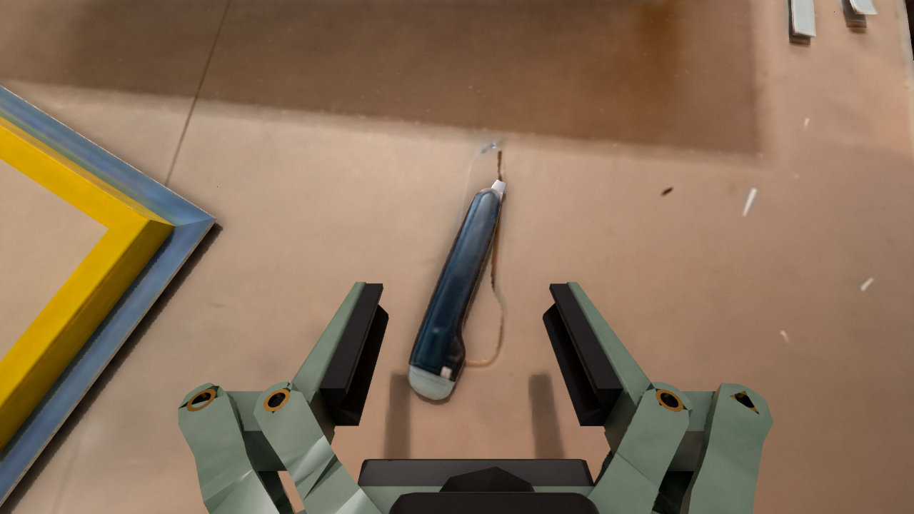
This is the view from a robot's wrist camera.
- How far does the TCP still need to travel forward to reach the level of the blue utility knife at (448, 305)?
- 2.3 cm
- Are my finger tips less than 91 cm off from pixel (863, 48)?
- Yes
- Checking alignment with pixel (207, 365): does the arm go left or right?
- Left
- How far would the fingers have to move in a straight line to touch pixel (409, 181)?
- 10.4 cm
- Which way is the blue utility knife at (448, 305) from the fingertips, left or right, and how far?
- Left: 1.0 cm
